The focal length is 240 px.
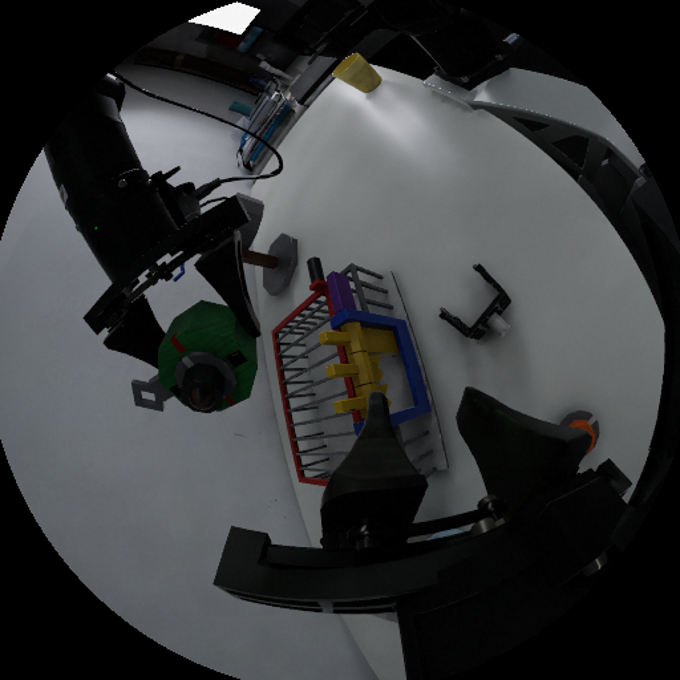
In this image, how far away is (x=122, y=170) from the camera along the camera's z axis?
7.0cm

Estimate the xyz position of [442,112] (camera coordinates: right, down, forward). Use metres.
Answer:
(0.147, -0.324, 0.216)

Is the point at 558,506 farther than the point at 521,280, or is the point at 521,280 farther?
the point at 521,280

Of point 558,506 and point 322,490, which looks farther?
point 322,490

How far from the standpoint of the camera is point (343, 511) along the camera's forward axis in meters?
0.047

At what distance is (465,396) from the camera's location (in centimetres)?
11.0

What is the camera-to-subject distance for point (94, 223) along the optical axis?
7.0 centimetres

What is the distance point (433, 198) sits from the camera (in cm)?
24.2

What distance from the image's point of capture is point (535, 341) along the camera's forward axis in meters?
0.164

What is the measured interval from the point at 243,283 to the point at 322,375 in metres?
0.226

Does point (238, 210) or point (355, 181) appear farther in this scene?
point (355, 181)

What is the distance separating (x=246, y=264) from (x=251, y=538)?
2.167ft

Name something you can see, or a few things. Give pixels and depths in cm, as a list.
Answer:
- yellow block [365,372]: 19.1 cm
- black slatted bracket [494,311]: 17.2 cm
- post [278,268]: 47.9 cm
- purple block [336,290]: 21.2 cm
- green octagonal block [222,328]: 13.4 cm

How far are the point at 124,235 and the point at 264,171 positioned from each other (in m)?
0.818

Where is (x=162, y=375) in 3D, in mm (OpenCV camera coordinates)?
(-115, 23, 128)

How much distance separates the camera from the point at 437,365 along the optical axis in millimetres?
238

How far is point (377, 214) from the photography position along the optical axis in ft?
1.007

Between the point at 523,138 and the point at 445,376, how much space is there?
28.9 centimetres
